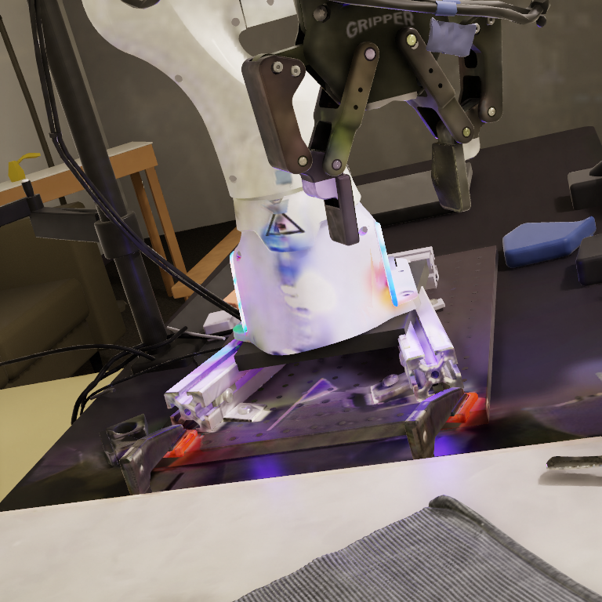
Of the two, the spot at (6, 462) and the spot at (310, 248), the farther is the spot at (6, 462).
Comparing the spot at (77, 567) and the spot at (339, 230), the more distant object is the spot at (77, 567).
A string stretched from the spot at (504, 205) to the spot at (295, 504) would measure 32.4 inches.
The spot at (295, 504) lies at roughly 26.9 inches from the camera.
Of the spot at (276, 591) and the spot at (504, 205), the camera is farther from the spot at (504, 205).
